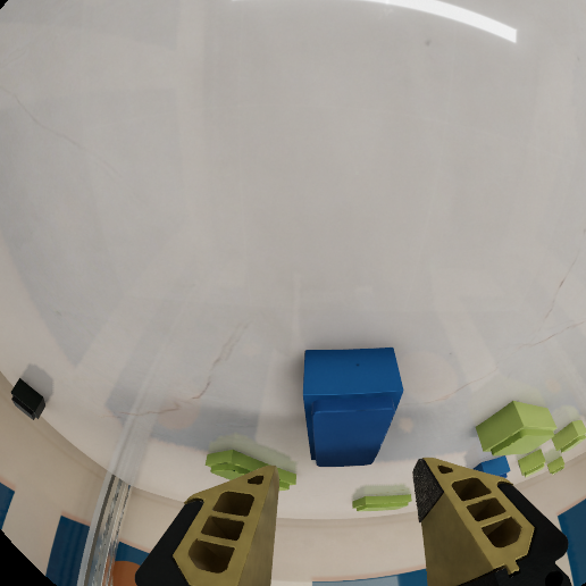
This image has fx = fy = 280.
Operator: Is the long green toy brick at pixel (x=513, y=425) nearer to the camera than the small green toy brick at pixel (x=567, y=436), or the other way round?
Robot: The long green toy brick
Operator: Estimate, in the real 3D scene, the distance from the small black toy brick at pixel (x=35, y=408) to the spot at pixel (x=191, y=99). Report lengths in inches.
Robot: Roughly 11.8 inches
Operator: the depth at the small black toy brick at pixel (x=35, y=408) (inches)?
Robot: Roughly 7.0 inches
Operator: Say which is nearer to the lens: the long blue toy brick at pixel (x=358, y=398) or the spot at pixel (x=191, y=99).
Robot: The spot at pixel (x=191, y=99)
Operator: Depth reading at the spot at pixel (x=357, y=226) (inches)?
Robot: Roughly 2.8 inches
